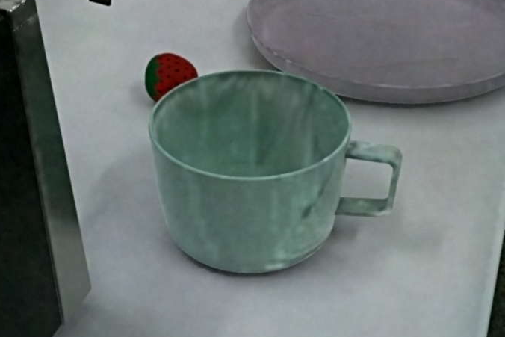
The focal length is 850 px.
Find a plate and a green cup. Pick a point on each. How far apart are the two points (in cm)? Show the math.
Plate: pixel (376, 7), depth ≈ 83.4 cm
Green cup: pixel (252, 172), depth ≈ 61.2 cm
Difference across the image ≈ 20.0 cm
Depth difference = 83.4 − 61.2 = 22.2 cm
Distance = √(difference across the image² + depth difference²) = √(20.0² + 22.2²) = 29.9 cm
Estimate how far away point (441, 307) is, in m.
0.50
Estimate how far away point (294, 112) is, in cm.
58.2
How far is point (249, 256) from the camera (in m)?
0.51
